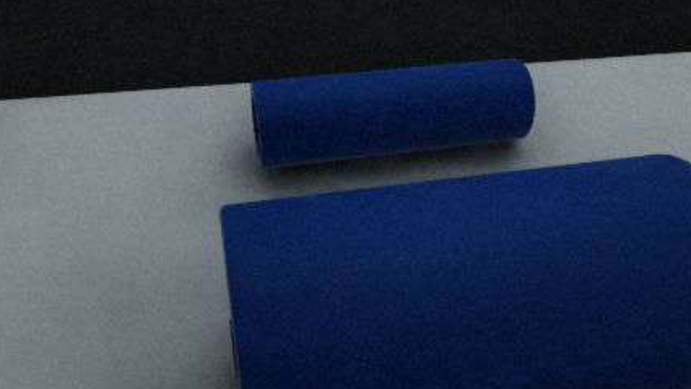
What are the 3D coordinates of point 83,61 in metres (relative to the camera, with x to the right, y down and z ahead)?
(-0.058, -0.030, 0.166)

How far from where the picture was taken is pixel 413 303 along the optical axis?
73 millimetres

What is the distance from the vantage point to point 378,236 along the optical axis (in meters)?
0.077

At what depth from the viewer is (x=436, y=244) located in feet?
0.250

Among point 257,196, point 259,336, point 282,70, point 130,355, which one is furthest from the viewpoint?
point 282,70

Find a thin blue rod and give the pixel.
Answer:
(462, 111)

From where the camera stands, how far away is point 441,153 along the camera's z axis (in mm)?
136

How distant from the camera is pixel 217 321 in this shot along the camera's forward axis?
0.109 m

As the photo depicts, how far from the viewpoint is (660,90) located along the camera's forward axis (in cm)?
15.3

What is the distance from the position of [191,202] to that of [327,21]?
0.074 m

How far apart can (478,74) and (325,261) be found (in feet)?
0.219

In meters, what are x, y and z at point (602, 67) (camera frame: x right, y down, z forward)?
(0.057, -0.028, 0.158)

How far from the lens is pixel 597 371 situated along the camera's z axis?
7.6cm

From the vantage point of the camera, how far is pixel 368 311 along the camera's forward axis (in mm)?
72

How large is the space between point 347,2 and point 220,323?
0.350ft

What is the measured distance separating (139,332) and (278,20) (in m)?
0.098

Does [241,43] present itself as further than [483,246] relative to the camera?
Yes

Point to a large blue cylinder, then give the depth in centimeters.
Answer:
[434, 354], 7.3 centimeters

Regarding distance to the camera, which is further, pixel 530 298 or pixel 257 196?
pixel 257 196
